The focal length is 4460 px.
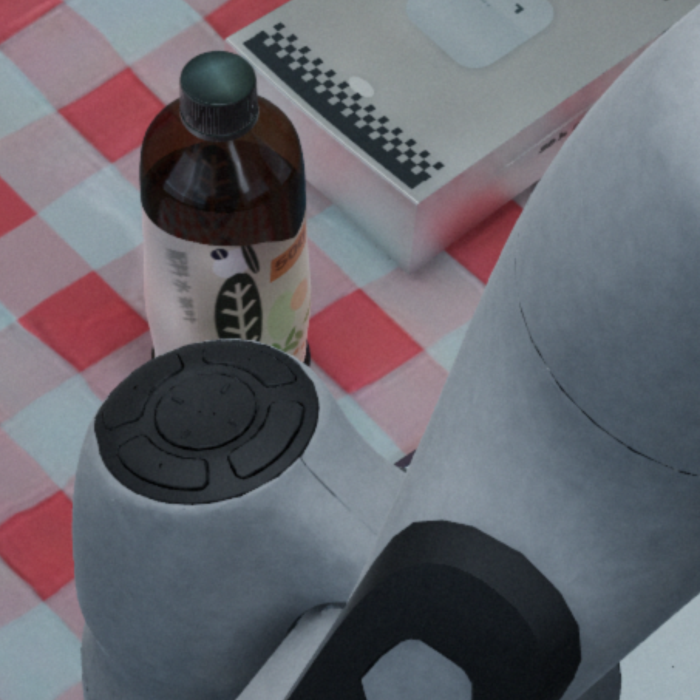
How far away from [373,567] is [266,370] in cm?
17.6

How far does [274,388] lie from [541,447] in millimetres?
215

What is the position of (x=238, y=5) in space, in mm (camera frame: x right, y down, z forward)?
(-49, -153, 1975)

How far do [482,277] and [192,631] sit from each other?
1.738ft

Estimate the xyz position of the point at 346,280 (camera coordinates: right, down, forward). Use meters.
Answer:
(-0.001, -0.029, 1.883)

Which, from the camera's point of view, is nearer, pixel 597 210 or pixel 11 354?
pixel 597 210

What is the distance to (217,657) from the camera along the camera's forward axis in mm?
1391

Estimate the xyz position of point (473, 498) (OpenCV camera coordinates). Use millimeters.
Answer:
(33, 39, 1181)

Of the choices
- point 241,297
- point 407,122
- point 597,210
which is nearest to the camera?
point 597,210

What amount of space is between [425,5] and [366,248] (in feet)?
0.362

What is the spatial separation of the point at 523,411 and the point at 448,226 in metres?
0.724

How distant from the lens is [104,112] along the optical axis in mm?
1940

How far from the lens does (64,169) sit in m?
1.921

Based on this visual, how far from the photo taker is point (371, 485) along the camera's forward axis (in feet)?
4.469

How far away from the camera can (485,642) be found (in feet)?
3.889

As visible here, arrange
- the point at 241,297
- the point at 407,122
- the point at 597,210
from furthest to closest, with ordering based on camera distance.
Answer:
the point at 407,122 → the point at 241,297 → the point at 597,210

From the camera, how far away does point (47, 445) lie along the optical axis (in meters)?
1.830

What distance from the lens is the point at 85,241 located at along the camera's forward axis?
189.7 centimetres

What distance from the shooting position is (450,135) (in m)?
1.876

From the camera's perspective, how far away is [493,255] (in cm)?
189.4

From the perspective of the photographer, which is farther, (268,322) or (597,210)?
(268,322)

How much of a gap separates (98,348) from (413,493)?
0.676 meters
